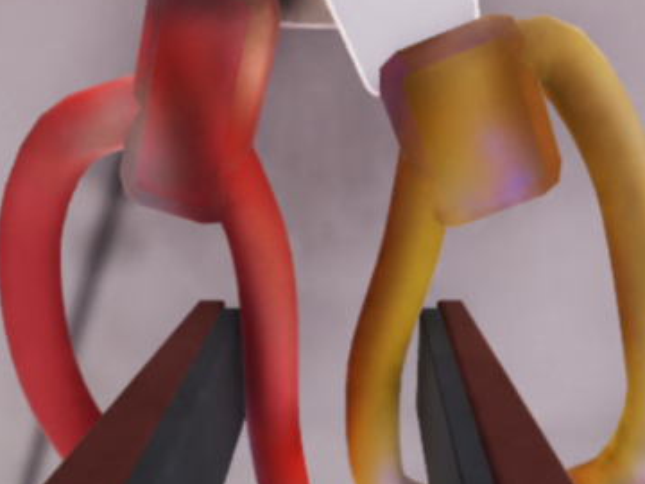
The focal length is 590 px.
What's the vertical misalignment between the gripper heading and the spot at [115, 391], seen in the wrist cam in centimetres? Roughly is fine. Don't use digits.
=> Down by four centimetres.
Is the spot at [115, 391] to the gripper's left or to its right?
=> Left.
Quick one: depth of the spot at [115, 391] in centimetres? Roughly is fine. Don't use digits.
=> Eighteen centimetres.
